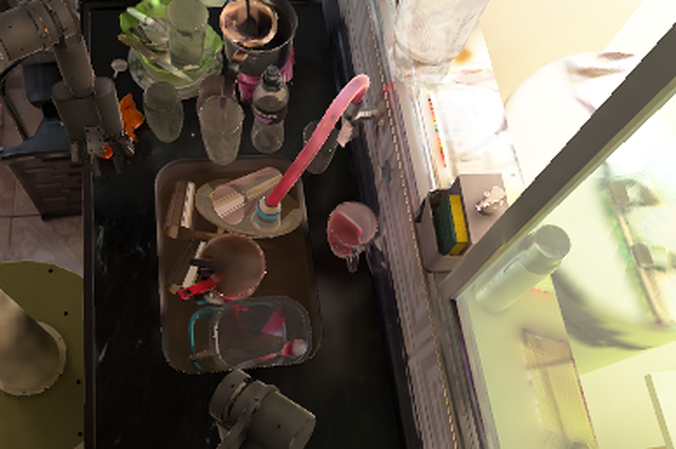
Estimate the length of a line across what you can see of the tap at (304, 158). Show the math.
Real span: about 29.2 cm
Endpoints: (258, 231), (359, 75)
Apparent span = sqrt((359 - 258)^2 + (231 - 75)^2) = 186 px
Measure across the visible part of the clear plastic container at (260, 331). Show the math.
Real span: about 19.6 cm
Endpoints: (209, 336), (309, 327)
Apparent span = sqrt((309 - 209)^2 + (336 - 327)^2) = 100 px
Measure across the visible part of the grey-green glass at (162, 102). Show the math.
Real span: about 11.5 cm
Endpoints: (162, 81), (162, 140)
Apparent span = 140 - 81 = 59 px
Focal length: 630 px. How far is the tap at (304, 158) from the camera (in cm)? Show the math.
Distance from the camera = focal length * real span / apparent span = 630 * 29.2 / 186 = 98.9 cm
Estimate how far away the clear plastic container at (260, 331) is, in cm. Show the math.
Distance from the camera = focal length * real span / apparent span = 630 * 19.6 / 100 = 123.5 cm
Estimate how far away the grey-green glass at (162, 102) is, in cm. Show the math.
Distance from the camera = focal length * real span / apparent span = 630 * 11.5 / 59 = 122.8 cm
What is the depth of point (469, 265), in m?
0.850
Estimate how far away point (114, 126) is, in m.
1.066
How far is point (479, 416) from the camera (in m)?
0.876
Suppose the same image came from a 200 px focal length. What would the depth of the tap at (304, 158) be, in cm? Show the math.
Distance from the camera = focal length * real span / apparent span = 200 * 29.2 / 186 = 31.4 cm
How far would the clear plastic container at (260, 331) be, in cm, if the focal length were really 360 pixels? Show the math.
Distance from the camera = focal length * real span / apparent span = 360 * 19.6 / 100 = 70.6 cm
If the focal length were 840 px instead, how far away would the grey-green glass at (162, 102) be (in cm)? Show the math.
Distance from the camera = focal length * real span / apparent span = 840 * 11.5 / 59 = 163.7 cm
